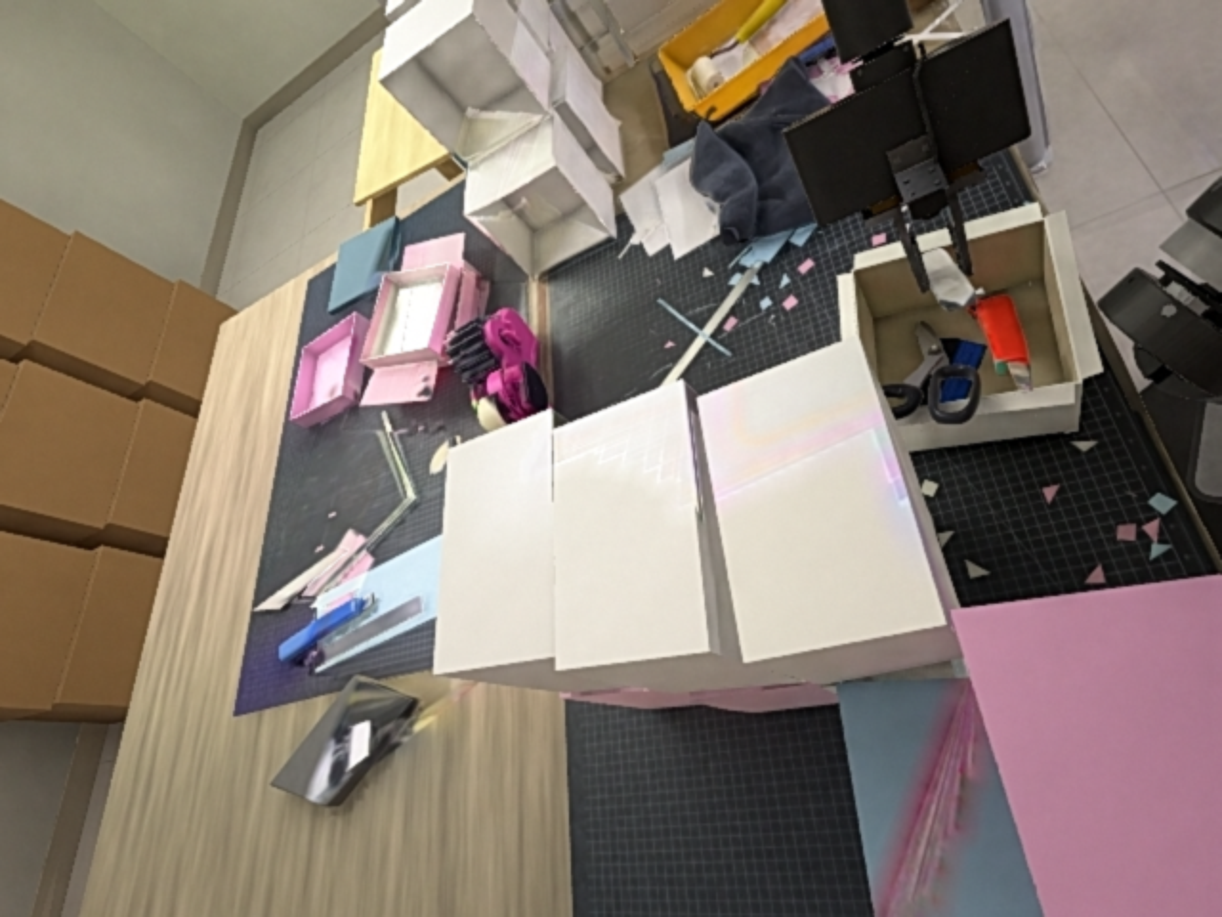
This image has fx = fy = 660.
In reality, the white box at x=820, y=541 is 122 mm wide.
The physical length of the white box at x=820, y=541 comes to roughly 197 mm.
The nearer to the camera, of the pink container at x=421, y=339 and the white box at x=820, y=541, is the white box.
